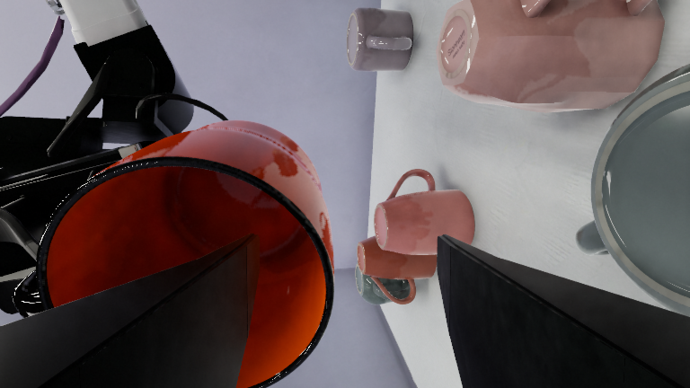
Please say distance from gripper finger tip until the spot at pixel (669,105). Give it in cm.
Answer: around 13.8 cm
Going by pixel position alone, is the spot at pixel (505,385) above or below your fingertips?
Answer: below
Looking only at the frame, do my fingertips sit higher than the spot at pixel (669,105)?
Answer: no
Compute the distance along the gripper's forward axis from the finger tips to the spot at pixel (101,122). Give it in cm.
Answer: around 17.0 cm
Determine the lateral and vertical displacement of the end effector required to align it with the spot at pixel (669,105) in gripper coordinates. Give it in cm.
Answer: 12.1 cm to the right / 5.8 cm up
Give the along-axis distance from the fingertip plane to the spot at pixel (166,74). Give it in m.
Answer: around 0.180 m
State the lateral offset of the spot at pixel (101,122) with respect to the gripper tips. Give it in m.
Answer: 0.187 m to the left
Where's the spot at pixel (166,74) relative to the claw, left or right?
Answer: left
